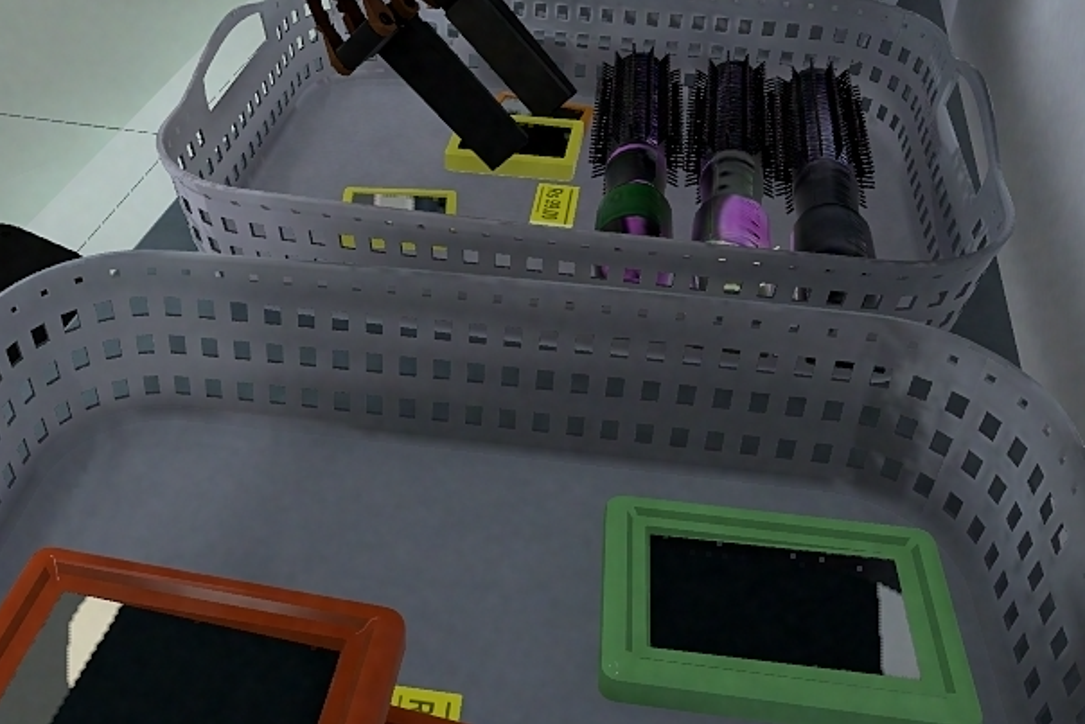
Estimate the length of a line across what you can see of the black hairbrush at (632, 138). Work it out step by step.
Actual span ≈ 4.5 cm
Edges: (591, 134), (684, 144)
Apparent span = √((684 − 591)² + (144 − 134)²) = 94 px
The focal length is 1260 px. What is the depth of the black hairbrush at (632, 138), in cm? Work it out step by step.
Depth = focal length × actual span ÷ apparent span = 1260 × 4.5 ÷ 94 = 60.3 cm
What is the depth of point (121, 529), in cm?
42.3
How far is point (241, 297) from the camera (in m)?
0.45
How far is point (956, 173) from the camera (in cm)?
53.5
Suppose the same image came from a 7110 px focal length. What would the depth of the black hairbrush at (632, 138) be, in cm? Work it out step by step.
Depth = focal length × actual span ÷ apparent span = 7110 × 4.5 ÷ 94 = 340.4 cm
